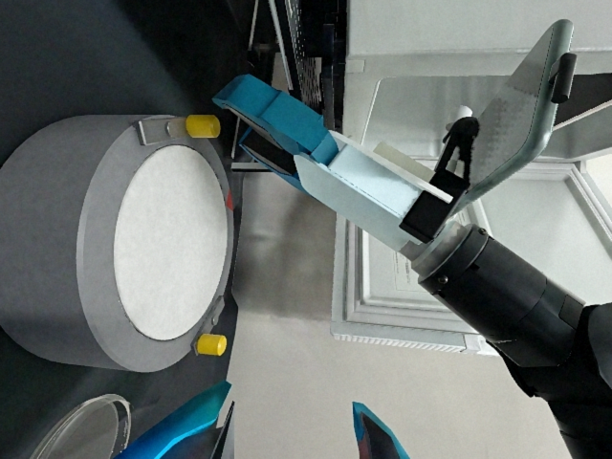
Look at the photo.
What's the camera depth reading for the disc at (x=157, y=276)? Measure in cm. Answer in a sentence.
I'd say 21 cm.
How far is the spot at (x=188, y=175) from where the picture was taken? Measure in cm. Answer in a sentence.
I'd estimate 24 cm.
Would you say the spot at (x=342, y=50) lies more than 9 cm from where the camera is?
Yes
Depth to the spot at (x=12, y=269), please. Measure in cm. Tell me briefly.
15 cm.
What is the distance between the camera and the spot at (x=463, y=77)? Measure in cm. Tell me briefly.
Somewhere near 50 cm.
